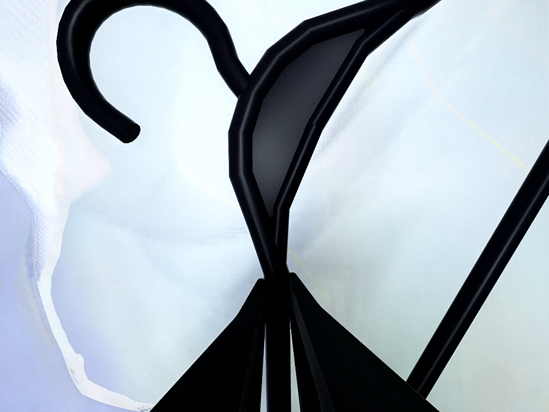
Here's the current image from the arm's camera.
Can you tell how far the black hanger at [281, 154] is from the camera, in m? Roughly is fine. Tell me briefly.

Estimated at 0.10 meters.

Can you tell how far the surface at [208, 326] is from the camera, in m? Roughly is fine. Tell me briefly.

Estimated at 0.25 meters.

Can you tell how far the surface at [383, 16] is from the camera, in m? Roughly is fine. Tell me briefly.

Estimated at 0.09 meters.

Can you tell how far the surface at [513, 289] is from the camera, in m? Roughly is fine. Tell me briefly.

Estimated at 0.19 meters.

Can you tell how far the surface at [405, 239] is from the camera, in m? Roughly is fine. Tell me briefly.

Estimated at 0.20 meters.

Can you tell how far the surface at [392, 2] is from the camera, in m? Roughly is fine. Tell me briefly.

Estimated at 0.09 meters.

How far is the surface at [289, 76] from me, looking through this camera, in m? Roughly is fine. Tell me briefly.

About 0.09 meters.

